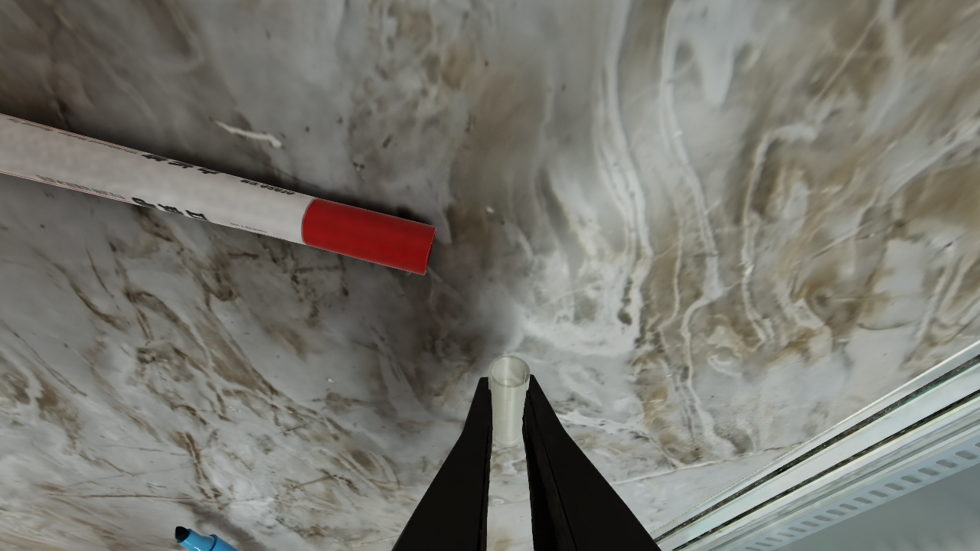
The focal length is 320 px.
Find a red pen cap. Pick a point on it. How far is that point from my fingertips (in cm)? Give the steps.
Where the fingertips would meet: pixel (507, 389), depth ≈ 13.0 cm
Red pen cap: pixel (336, 223), depth ≈ 9.5 cm
Forward = object depth - fingertip depth = 9.5 - 13.0 = -3.5 cm
Right of the fingertips ≈ -5.3 cm
Down from the fingertips ≈ -6.2 cm
Distance = √(forward² + right² + down²) = √((-3.5)² + (-5.3)² + (-6.2)²) = 8.9 cm
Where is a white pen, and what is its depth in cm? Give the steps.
Position in the image: (284, 222)
Edges: (146, 206), (159, 156)
Size in pixels = √((159 - 146)² + (206 - 156)²) = 52 px
True size ≈ 1.5 cm
Distance = focal length × true size / size in pixels = 320 × 1.5 / 52 = 9.2 cm
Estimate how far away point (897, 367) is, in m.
0.155
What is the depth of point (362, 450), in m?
0.187
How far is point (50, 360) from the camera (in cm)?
14.5
